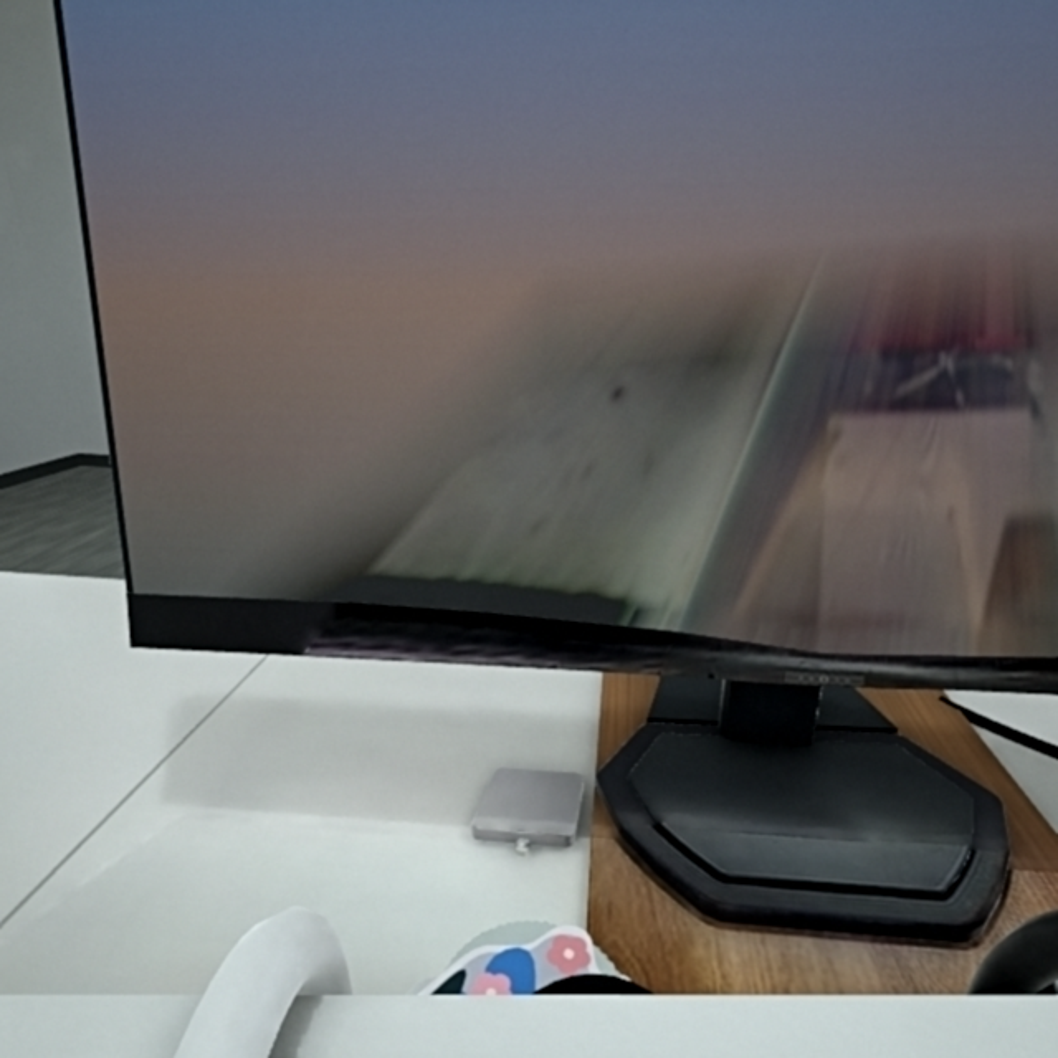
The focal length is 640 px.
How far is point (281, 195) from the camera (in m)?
0.283
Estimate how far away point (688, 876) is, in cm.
30.5
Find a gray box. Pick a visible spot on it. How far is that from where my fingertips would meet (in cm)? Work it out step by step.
Where the fingertips would meet: pixel (518, 990), depth: about 11.2 cm
Gray box: pixel (533, 804), depth: about 36.3 cm
Forward = object depth - fingertip depth = 36.3 - 11.2 = 25.1 cm
Right of the fingertips: about 0.4 cm
Down from the fingertips: about 7.6 cm
Total distance = sqrt(forward^2 + right^2 + down^2) = sqrt(25.1^2 + 0.4^2 + 7.6^2) = 26.2 cm
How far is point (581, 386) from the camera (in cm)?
28.7
